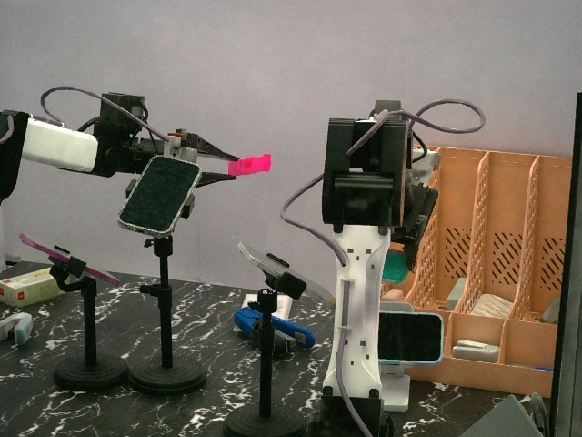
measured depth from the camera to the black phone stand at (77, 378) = 1.91 meters
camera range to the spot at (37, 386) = 1.92 meters
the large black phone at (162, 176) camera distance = 1.84 meters
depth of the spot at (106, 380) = 1.91 meters
